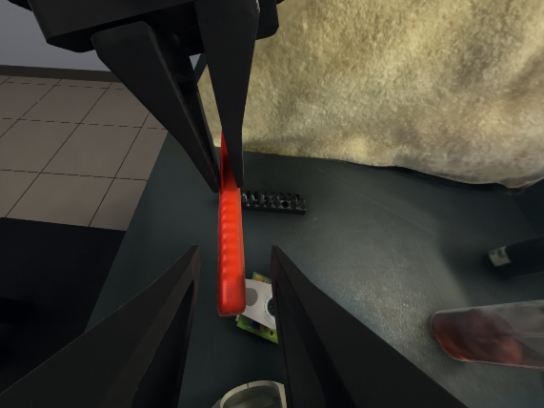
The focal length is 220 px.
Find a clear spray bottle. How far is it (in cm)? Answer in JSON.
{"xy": [525, 333], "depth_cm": 11.4}
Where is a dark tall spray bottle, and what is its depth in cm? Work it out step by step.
Location: (534, 251)
Edge pixels: (517, 242), (527, 275)
Size in pixels = √((527 − 517)² + (275 − 242)²) = 34 px
Real size ≈ 2.7 cm
Distance = focal length × real size ÷ size in pixels = 220 × 2.7 ÷ 34 = 17.5 cm
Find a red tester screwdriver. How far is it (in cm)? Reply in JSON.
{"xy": [231, 260], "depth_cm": 9.9}
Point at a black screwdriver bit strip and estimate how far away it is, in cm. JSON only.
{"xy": [264, 203], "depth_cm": 22.4}
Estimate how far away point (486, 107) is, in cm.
19.3
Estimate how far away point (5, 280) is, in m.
0.64
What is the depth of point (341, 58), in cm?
20.1
